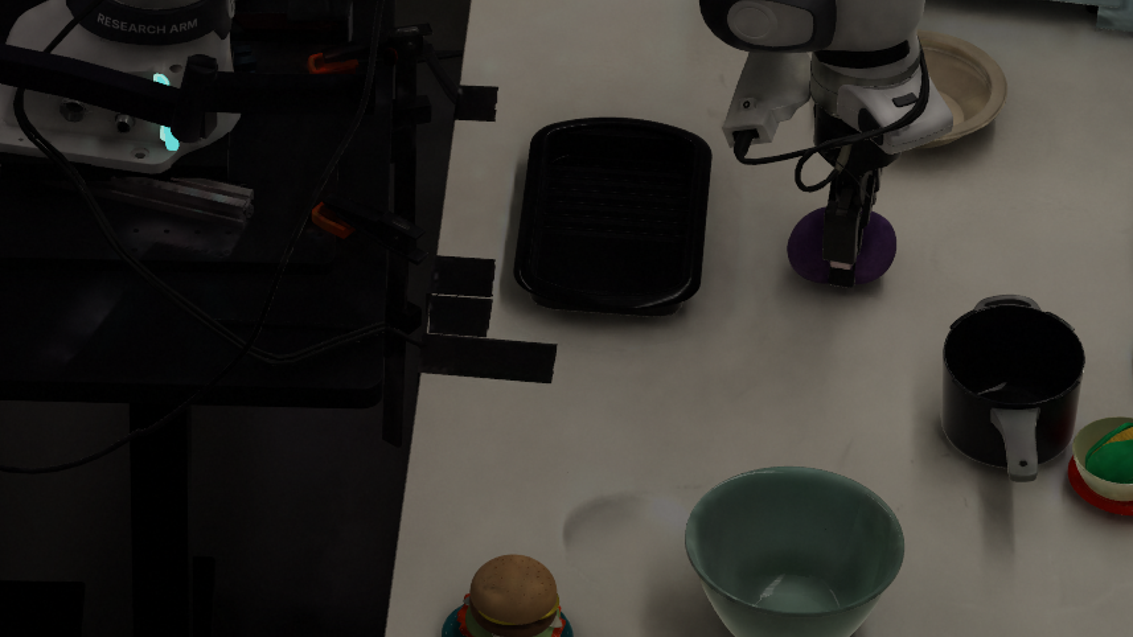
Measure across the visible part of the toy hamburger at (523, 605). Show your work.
Real size ~ 7.9 cm
Edge pixels: (461, 622), (558, 597)
Size in the image = sqrt((558 - 461)**2 + (622 - 597)**2) = 100 px
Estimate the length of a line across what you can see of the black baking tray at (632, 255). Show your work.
Real size ~ 15.4 cm
Edge pixels: (522, 207), (705, 224)
Size in the image = sqrt((705 - 522)**2 + (224 - 207)**2) = 184 px
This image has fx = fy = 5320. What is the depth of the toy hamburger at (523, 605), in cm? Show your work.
Distance from the camera = focal length * real size / size in the image = 5320 * 7.9 / 100 = 420.3 cm
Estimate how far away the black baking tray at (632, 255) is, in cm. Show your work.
Distance from the camera = focal length * real size / size in the image = 5320 * 15.4 / 184 = 445.3 cm
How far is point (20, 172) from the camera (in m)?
4.41
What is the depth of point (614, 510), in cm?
418.8
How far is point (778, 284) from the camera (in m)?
4.42
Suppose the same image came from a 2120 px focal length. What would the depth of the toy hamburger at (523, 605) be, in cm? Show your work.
Distance from the camera = focal length * real size / size in the image = 2120 * 7.9 / 100 = 167.5 cm
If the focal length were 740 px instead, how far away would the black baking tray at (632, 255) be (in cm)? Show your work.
Distance from the camera = focal length * real size / size in the image = 740 * 15.4 / 184 = 61.9 cm
